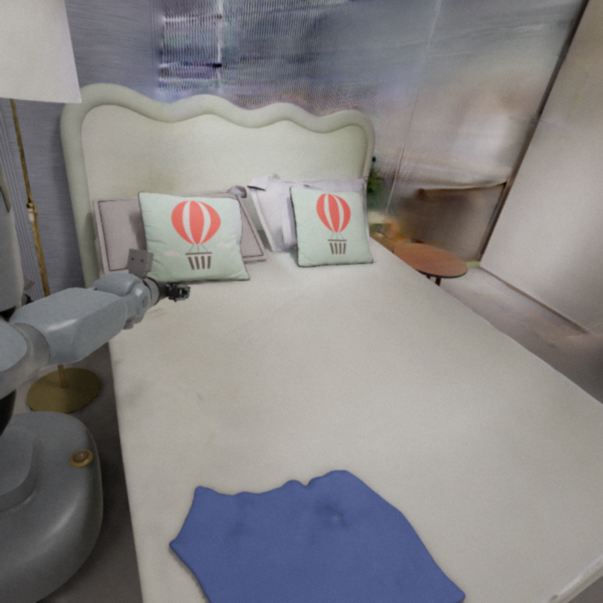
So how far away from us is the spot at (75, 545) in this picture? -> The camera is 107.6 cm from the spot at (75, 545).
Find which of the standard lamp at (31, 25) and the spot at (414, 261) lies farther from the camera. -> The spot at (414, 261) sits farther back.
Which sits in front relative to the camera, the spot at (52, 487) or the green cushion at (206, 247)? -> That's the spot at (52, 487).
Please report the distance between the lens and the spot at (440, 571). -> I'd estimate 82.5 cm.
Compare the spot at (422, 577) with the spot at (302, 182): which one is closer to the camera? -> The spot at (422, 577), by the look of it.
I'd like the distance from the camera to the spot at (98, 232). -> About 174.4 cm.
